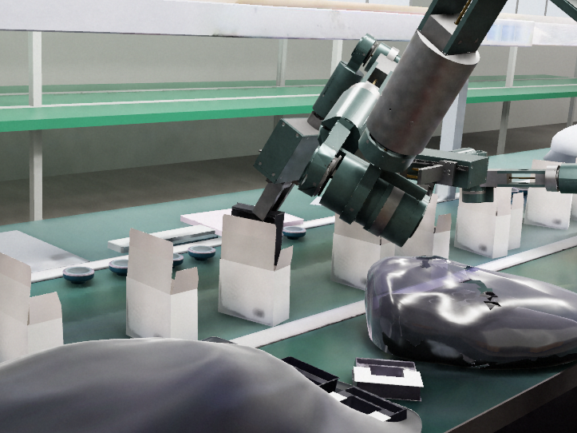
The depth at the spot at <430, 250> is 1.64m.
The spot at <526, 395> is at a depth of 1.18m.
In the depth comparison of the spot at <173, 13> and the spot at <100, 365>, the closer one is the spot at <100, 365>.
The distance of the spot at <536, 266> from the white carton at <251, 254> is about 0.72m.
The range from the camera to the white carton at <251, 254> is 1.34m.
The Euclidean distance from the spot at <526, 395> to the spot at <575, 152> measures 2.00m.
